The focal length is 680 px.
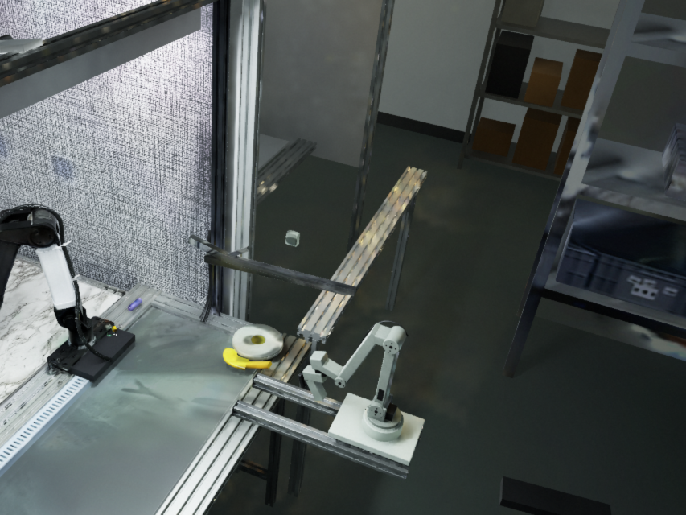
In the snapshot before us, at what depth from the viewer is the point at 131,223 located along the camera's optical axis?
1.962 meters

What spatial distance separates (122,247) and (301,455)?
90.4 cm

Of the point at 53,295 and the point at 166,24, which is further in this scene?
the point at 53,295

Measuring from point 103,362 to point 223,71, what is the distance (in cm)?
80.5

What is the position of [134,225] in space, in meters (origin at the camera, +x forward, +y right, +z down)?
(1.963, -0.606, -0.092)

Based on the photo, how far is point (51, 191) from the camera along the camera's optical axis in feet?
6.597

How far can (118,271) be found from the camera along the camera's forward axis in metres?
2.085

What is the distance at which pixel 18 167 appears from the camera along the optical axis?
6.582 feet

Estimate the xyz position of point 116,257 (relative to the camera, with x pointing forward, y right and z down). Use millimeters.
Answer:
(2059, -692, 1)

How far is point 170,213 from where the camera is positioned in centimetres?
189.1

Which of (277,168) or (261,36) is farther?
(277,168)

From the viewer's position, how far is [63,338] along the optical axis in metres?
1.841

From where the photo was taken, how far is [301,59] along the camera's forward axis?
114.59 inches

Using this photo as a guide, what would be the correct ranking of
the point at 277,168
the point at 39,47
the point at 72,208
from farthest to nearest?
the point at 277,168
the point at 72,208
the point at 39,47

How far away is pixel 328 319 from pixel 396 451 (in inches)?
22.21

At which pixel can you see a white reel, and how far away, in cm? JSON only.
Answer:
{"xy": [254, 339], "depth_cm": 188.7}

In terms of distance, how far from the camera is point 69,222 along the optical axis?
205.2cm

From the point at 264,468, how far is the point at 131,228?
3.070ft
